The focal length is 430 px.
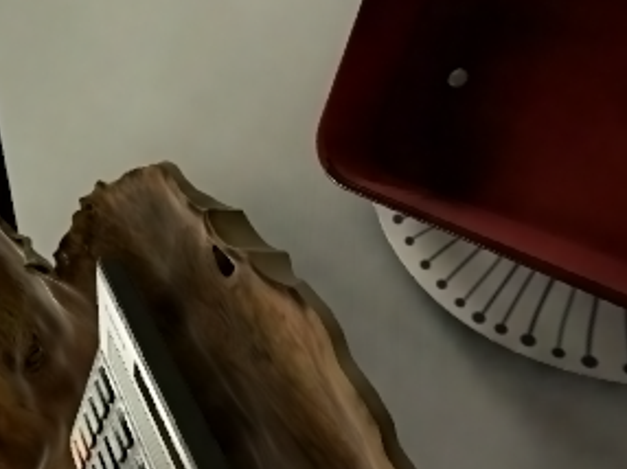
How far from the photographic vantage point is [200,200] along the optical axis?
10.3 centimetres

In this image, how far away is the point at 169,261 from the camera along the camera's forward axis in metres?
0.132

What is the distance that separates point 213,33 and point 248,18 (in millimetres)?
18

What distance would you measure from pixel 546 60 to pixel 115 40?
0.616 ft

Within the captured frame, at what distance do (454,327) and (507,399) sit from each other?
20 mm

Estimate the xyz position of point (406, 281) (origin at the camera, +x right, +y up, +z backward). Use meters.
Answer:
(0.023, -0.013, -0.132)

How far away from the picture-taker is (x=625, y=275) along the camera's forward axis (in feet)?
0.241

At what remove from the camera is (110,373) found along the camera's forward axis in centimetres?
14.9

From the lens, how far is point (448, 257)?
118 mm

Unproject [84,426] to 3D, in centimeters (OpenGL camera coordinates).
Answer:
(-10.4, -8.5, -17.2)

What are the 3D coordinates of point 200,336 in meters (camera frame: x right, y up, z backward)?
(-0.039, -0.033, -0.133)

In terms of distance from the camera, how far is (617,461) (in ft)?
0.368

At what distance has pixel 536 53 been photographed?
84mm

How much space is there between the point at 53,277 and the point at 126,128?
81 millimetres

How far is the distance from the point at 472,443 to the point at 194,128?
0.464ft

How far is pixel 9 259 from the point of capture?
0.621ft

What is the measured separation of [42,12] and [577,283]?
29.2 cm

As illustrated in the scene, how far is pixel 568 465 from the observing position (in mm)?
117
